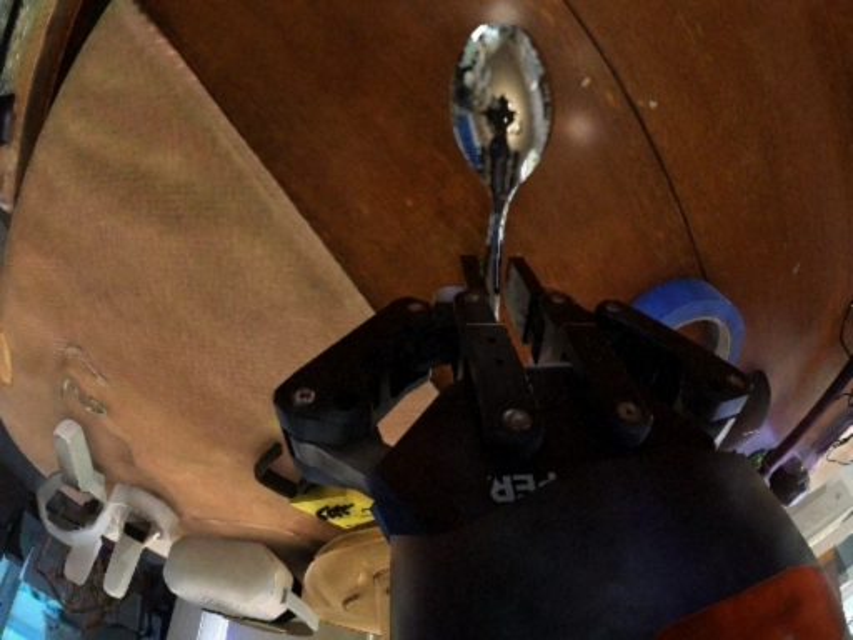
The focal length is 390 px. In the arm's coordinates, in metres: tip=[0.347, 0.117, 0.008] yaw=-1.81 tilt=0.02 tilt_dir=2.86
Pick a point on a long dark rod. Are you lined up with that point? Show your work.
Long dark rod: at (848, 370)
Where the gripper would land: (477, 242)
Gap right in the image ~ 0.434 m
Gap up in the image ~ -0.098 m
Image right, in the arm's axes = (cos(yaw), sin(yaw)) = (cos(-1.81), sin(-1.81)) = (-0.237, -0.972)
Image up, in the arm's axes = (-sin(yaw), cos(yaw)) = (0.972, -0.237)
Move = gap right * image right + gap up * image up = 0.434 * (-0.237, -0.972) + (-0.098) * (0.972, -0.237) = (-0.198, -0.399) m
Goal = tip + move = (0.347, 0.117) + (-0.198, -0.399) = (0.149, -0.282) m
Distance to move = sqrt((-0.198)**2 + (-0.399)**2) = 0.445 m
Lined up (within 0.02 m)? 0.445 >= 0.02, so no
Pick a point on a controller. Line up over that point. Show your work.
Controller: at (69, 439)
Where the gripper would land: (477, 242)
Gap right in the image ~ -0.370 m
Gap up in the image ~ -0.166 m
Image right, in the arm's axes = (cos(yaw), sin(yaw)) = (cos(-1.81), sin(-1.81)) = (-0.237, -0.972)
Image up, in the arm's axes = (-sin(yaw), cos(yaw)) = (0.972, -0.237)
Move = gap right * image right + gap up * image up = -0.370 * (-0.237, -0.972) + (-0.166) * (0.972, -0.237) = (-0.074, 0.399) m
Goal = tip + move = (0.347, 0.117) + (-0.074, 0.399) = (0.273, 0.516) m
Distance to move = sqrt((-0.074)**2 + 0.399**2) = 0.406 m
Lined up before moving (within 0.02 m)? 0.406 >= 0.02, so no
